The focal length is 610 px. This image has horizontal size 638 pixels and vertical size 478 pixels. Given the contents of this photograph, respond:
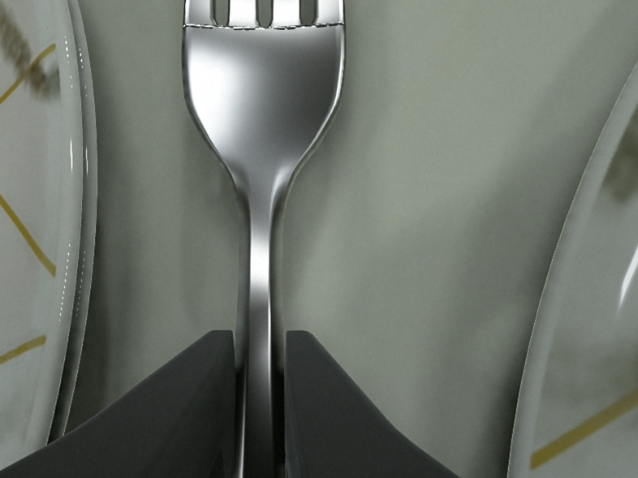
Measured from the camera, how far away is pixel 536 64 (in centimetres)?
9.3

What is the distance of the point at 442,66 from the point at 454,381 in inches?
1.94

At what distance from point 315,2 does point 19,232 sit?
0.195 feet

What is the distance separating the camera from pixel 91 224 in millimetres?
95

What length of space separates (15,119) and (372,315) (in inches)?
2.68

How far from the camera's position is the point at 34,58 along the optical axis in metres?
0.10

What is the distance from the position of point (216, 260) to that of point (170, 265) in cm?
1.0

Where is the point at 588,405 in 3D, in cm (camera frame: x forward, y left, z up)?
(6.3, -2.7, -1.7)

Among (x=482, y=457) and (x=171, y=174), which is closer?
(x=482, y=457)

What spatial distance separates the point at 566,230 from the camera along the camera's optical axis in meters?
0.07

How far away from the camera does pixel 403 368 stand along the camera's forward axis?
93 millimetres

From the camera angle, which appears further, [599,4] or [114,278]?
[114,278]

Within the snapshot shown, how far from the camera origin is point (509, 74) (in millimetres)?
94

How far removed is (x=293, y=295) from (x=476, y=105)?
0.140 feet

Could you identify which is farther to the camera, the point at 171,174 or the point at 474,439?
the point at 171,174

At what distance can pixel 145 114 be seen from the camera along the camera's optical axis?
0.403 feet

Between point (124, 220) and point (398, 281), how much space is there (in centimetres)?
5.8

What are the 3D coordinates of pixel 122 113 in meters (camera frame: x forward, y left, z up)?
(0.126, 0.041, 0.026)

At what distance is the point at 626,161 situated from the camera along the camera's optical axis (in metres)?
0.07

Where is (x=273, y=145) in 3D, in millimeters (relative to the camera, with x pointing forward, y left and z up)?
(88, 7, 14)

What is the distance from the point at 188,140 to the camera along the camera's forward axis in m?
0.12
